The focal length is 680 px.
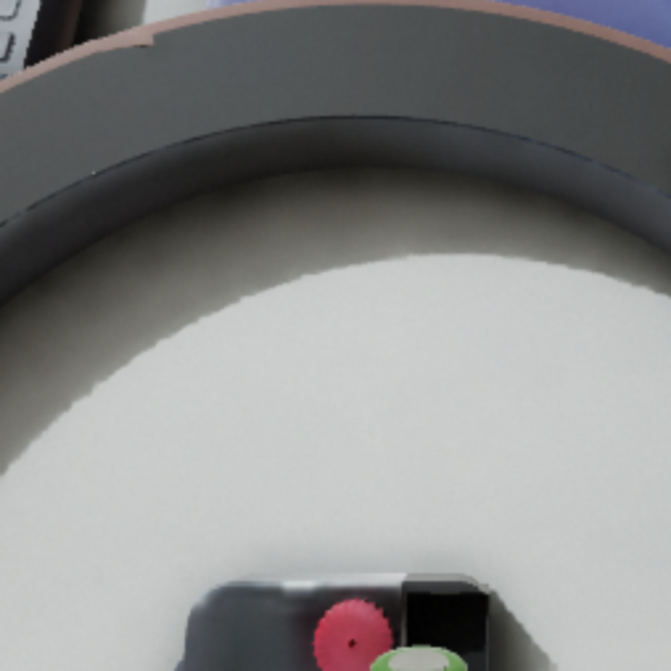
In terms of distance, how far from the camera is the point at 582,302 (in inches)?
5.92

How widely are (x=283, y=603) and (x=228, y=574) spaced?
0.023 m

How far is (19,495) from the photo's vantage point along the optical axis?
0.163m

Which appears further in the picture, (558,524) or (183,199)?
(183,199)

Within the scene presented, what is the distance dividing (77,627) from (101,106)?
0.110 meters

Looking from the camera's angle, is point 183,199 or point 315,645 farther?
point 183,199

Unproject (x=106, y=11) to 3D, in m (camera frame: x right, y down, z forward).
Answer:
(-0.066, -0.097, 0.212)

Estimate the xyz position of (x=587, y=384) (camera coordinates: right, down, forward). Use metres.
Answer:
(0.057, 0.011, 0.146)

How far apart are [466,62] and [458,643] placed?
4.79 inches

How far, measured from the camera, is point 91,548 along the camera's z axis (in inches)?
6.20

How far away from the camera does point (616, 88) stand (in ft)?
0.450

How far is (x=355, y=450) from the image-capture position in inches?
5.98

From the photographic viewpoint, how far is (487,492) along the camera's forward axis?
0.474 feet

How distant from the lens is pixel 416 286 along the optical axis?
15.9 centimetres

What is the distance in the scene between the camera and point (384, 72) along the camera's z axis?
0.484 feet

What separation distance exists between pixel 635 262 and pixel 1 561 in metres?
0.154

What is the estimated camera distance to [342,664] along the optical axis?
123 millimetres

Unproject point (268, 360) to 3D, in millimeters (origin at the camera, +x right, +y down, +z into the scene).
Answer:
(-14, 5, 161)

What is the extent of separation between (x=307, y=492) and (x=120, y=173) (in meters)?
0.080

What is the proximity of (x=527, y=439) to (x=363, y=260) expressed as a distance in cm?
5.7
